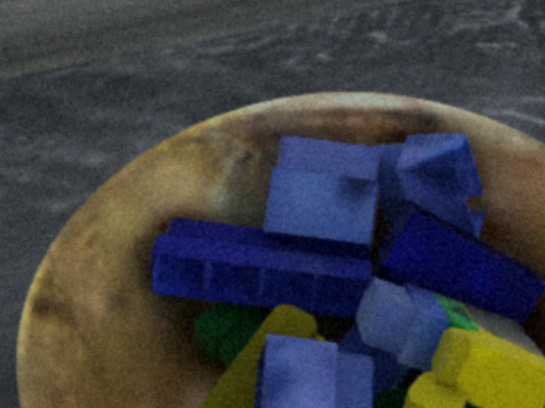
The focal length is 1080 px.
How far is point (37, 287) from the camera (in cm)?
58.5
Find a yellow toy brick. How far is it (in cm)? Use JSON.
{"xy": [489, 375], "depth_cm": 56.1}
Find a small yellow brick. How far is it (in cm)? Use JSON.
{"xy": [435, 407], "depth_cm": 55.0}
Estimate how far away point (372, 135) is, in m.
0.691
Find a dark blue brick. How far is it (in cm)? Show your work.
Position in the image: (468, 260)
Endpoints: (387, 236), (526, 315)
Size in the image = √((526 − 387)² + (315 − 236)²) = 160 px
Actual size ≈ 9.8 cm
Distance = focal length × actual size ÷ size in the image = 1080 × 9.8 ÷ 160 = 66.2 cm
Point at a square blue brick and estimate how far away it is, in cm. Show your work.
Position in the image: (316, 191)
Endpoints: (317, 238), (330, 141)
Size in the image = √((330 − 317)² + (238 − 141)²) = 98 px
Actual size ≈ 5.8 cm
Distance = focal length × actual size ÷ size in the image = 1080 × 5.8 ÷ 98 = 63.9 cm
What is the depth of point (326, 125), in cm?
68.7
